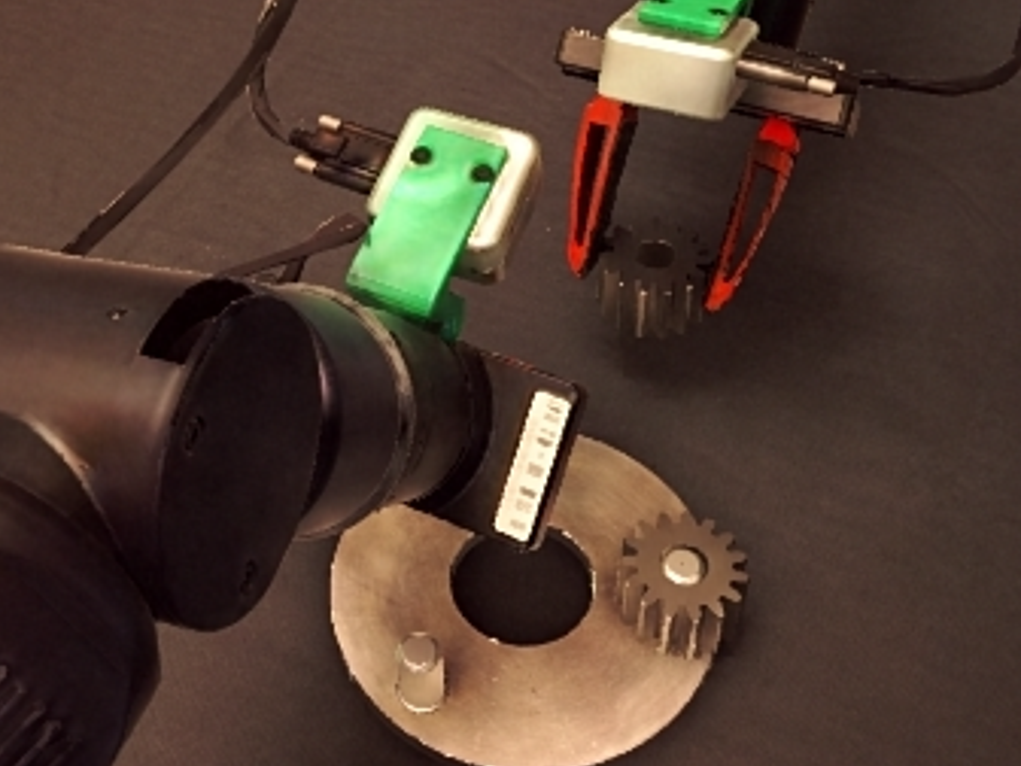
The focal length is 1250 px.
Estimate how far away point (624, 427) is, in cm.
50.2
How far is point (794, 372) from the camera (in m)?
0.515
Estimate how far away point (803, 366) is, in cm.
51.7
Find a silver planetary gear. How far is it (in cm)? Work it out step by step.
Pixel: (670, 287)
Endpoints: (640, 336), (662, 228)
Span in pixels = √((662 − 640)² + (336 − 228)²) = 110 px
Physical span ≈ 4.3 cm
Depth = focal length × physical span / span in pixels = 1250 × 4.3 / 110 = 48.9 cm
